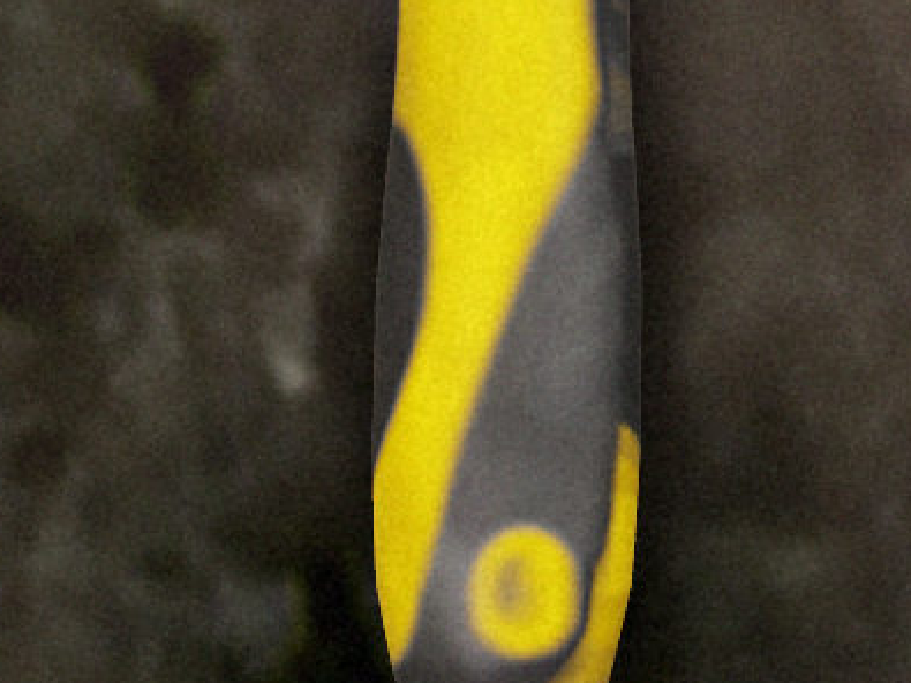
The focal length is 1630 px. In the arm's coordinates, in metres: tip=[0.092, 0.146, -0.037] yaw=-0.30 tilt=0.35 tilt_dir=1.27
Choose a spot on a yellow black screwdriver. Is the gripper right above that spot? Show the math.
Yellow black screwdriver: pixel (503, 5)
Spot straight below the gripper: (491, 433)
Gap right in the image ≈ 0.001 m
Gap up in the image ≈ 0.033 m
Image right, in the arm's axes = (cos(yaw), sin(yaw)) = (cos(-0.30), sin(-0.30)) = (0.955, -0.296)
Image up, in the arm's axes = (-sin(yaw), cos(yaw)) = (0.296, 0.955)
Move = gap right × image right + gap up × image up = 0.001 × (0.955, -0.296) + 0.033 × (0.296, 0.955) = (0.011, 0.031) m
New position = tip + move = (0.092, 0.146) + (0.011, 0.031) = (0.103, 0.177) m
Distance to move = √(0.011² + 0.031²) = 0.033 m
Lined up (within 0.02 m)? 0.033 ≥ 0.02, so no
